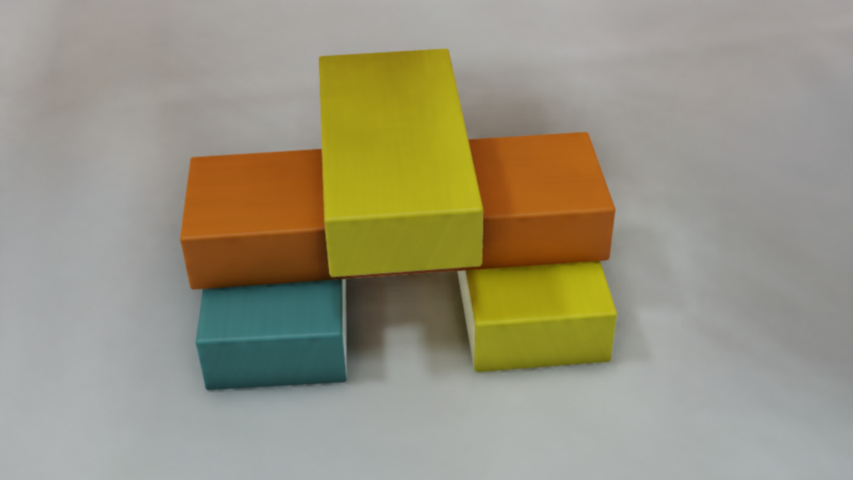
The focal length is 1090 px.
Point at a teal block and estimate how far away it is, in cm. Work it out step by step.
Pixel: (237, 320)
Endpoints: (195, 339), (346, 330)
Size in pixels = √((346 − 195)² + (339 − 330)²) = 151 px
Actual size ≈ 3.0 cm
Depth = focal length × actual size ÷ size in pixels = 1090 × 3.0 ÷ 151 = 21.7 cm
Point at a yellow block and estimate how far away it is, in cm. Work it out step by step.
Pixel: (416, 150)
Endpoints: (322, 166), (472, 157)
Size in pixels = √((472 − 322)² + (166 − 157)²) = 150 px
Actual size ≈ 2.9 cm
Depth = focal length × actual size ÷ size in pixels = 1090 × 2.9 ÷ 150 = 21.1 cm
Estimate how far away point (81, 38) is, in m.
0.338
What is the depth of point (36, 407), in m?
0.223
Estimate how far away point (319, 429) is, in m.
0.217
